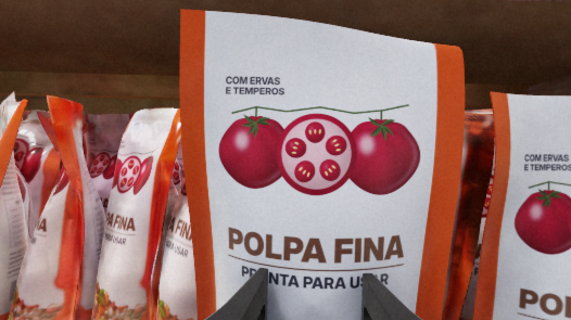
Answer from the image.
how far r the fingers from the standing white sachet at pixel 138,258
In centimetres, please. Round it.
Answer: Approx. 14 centimeters.
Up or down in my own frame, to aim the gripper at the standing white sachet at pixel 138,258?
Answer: Down.
